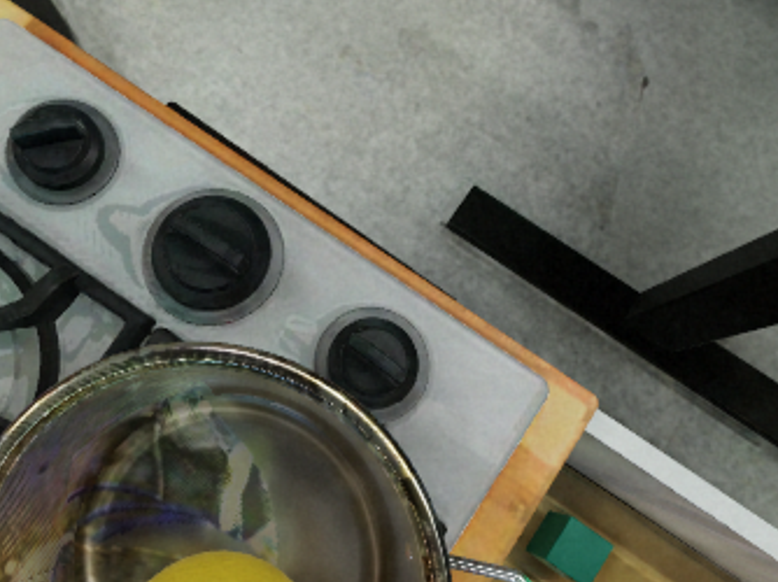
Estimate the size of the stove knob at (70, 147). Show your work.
Actual size ≈ 3.8 cm
Edges: (11, 147), (104, 147)
Size in pixels = 104 − 11 = 93 px
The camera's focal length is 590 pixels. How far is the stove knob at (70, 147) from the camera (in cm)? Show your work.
Depth = focal length × actual size ÷ size in pixels = 590 × 3.8 ÷ 93 = 24.1 cm
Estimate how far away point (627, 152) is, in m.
0.876
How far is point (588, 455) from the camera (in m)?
0.294
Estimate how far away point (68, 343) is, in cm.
24.1
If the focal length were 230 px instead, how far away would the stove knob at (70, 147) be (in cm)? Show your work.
Depth = focal length × actual size ÷ size in pixels = 230 × 3.8 ÷ 93 = 9.4 cm
